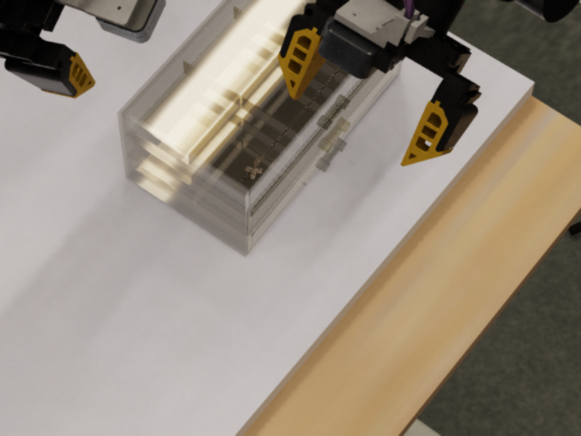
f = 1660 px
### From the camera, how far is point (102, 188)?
1.44 m.

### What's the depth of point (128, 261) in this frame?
1.41 m.

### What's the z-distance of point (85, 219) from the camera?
1.43 m.

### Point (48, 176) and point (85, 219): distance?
0.06 m.

